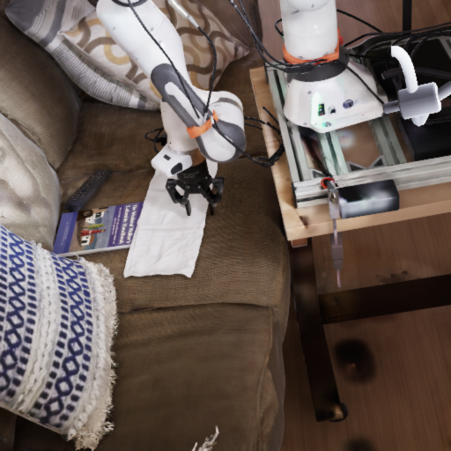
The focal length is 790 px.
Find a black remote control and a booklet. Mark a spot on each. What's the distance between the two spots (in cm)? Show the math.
Black remote control: at (83, 195), depth ≈ 209.6 cm
Booklet: at (81, 235), depth ≈ 200.7 cm
Gap across the image ≈ 10.4 cm
Depth gap = 209.6 − 200.7 = 8.9 cm
Total distance = √(gap across the image² + depth gap²) = √(10.4² + 8.9²) = 13.7 cm
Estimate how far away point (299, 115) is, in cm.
168.3
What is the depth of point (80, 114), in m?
2.440
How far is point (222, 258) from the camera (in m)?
1.846
